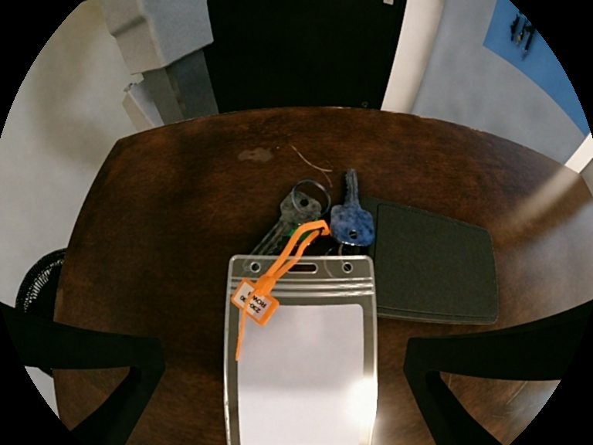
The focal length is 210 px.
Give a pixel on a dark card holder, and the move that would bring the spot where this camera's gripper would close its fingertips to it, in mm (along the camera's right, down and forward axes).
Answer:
(430, 280), offset (75, -18, 34)

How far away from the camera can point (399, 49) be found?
2.715 ft

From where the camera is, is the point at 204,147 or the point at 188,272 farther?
the point at 204,147

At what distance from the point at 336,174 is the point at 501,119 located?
0.850 metres

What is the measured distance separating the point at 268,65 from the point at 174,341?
1.384 meters

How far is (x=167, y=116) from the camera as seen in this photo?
17.03 inches

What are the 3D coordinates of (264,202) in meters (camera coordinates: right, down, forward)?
(-0.019, -0.011, 0.122)

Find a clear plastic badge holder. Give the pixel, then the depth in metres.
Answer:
[292, 365], 0.075 metres

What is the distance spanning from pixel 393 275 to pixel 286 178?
0.277 feet

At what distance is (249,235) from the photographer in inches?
4.40

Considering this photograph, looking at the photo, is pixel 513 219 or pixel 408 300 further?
pixel 513 219

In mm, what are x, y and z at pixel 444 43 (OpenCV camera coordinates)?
(779, -941, 633)

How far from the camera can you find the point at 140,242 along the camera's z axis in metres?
0.109

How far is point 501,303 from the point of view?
0.281 feet

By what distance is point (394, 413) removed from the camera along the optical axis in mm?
64

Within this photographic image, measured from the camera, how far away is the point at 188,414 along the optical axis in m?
0.064

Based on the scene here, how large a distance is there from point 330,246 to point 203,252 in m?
0.068

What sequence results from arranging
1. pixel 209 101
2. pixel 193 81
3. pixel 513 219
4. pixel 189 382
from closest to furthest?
pixel 189 382
pixel 513 219
pixel 193 81
pixel 209 101

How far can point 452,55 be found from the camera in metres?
0.612
